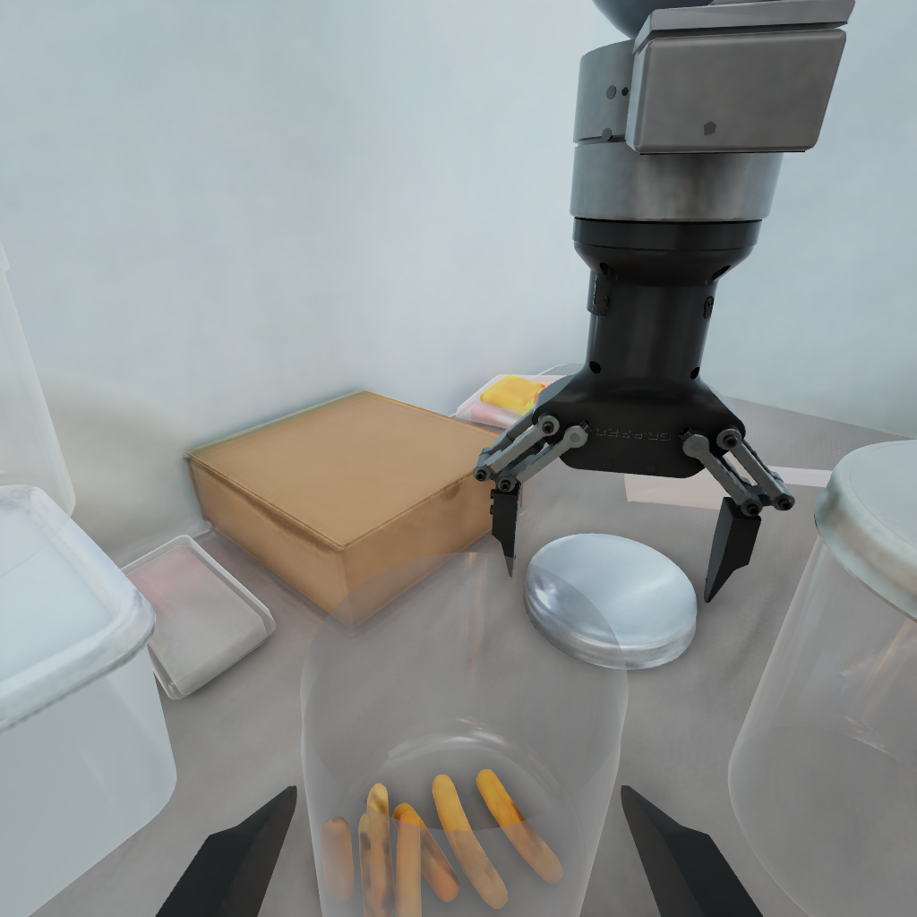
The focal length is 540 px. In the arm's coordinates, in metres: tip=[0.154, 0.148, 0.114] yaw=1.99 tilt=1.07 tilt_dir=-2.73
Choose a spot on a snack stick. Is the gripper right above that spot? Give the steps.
Snack stick: at (454, 818)
Spot straight below the gripper: (459, 815)
Gap right in the image ~ -0.001 m
Gap up in the image ~ -0.001 m
Image right, in the arm's axes = (cos(yaw), sin(yaw)) = (cos(1.99), sin(1.99)) = (-0.407, 0.913)
Image up, in the arm's axes = (-sin(yaw), cos(yaw)) = (-0.913, -0.407)
Move = gap right * image right + gap up * image up = -0.001 * (-0.407, 0.913) + (-0.001) * (-0.913, -0.407) = (0.001, -0.001) m
Target = tip + move = (0.154, 0.148) + (0.001, -0.001) = (0.155, 0.147) m
Length of the move = sqrt(0.001**2 + (-0.001)**2) = 0.001 m
Lined up (within 0.02 m)? 0.001 < 0.02, so yes
